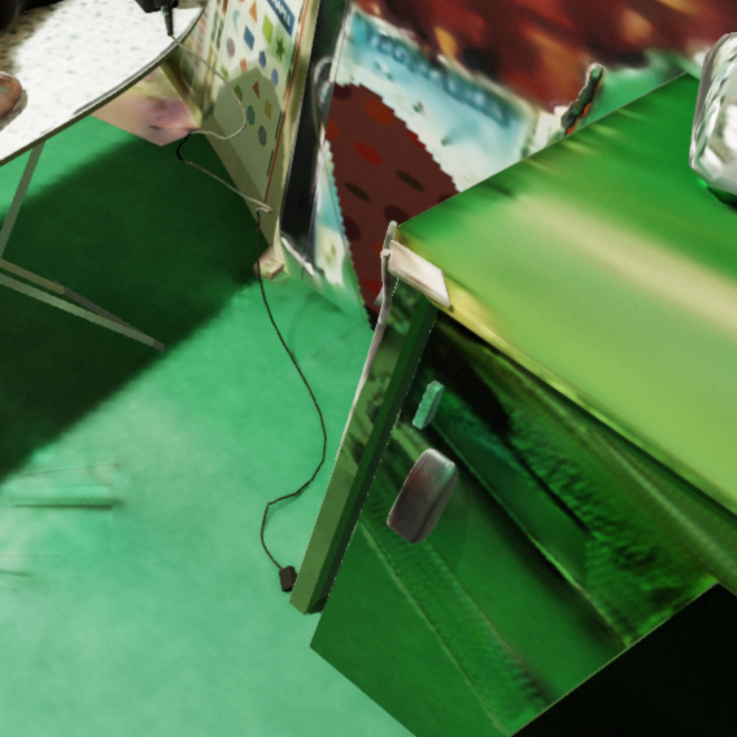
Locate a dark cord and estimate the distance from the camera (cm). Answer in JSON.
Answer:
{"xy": [287, 584], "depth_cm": 191.3}

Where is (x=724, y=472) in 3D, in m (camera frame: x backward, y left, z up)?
(-1.191, -0.342, -0.100)

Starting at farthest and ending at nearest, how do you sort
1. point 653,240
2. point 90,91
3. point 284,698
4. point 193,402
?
point 193,402 → point 284,698 → point 90,91 → point 653,240

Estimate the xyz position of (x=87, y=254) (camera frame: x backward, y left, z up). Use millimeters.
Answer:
(-2294, 536, 217)

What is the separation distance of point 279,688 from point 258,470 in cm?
39.3

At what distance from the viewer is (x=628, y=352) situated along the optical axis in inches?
49.99

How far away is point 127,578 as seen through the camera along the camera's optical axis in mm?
1879

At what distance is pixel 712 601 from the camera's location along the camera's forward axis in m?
2.098

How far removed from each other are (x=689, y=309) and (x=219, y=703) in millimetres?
911

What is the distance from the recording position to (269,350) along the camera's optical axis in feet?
7.346

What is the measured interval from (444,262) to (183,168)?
4.376ft

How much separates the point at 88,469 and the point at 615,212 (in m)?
1.004

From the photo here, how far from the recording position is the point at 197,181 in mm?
2493

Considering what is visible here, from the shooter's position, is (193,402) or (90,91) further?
(193,402)

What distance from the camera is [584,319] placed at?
128.7 cm

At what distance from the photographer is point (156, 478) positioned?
2.008 meters

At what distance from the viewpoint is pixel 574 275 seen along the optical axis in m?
1.328

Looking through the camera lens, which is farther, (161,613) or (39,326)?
(39,326)
